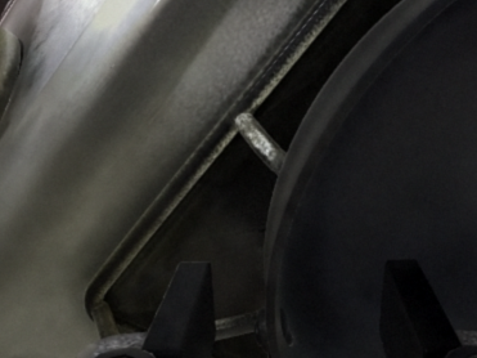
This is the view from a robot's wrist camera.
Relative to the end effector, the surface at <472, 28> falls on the right.
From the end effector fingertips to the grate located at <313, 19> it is 11 cm.
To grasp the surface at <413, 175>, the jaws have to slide right.
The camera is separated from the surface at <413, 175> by 20 cm.
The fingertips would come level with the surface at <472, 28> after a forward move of 7 cm.
